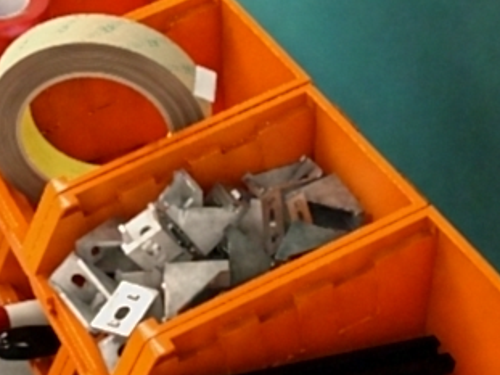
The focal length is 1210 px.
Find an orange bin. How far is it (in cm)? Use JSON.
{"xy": [270, 145], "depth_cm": 60.4}
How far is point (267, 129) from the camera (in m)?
0.596
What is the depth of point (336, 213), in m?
0.607
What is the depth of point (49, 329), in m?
0.677
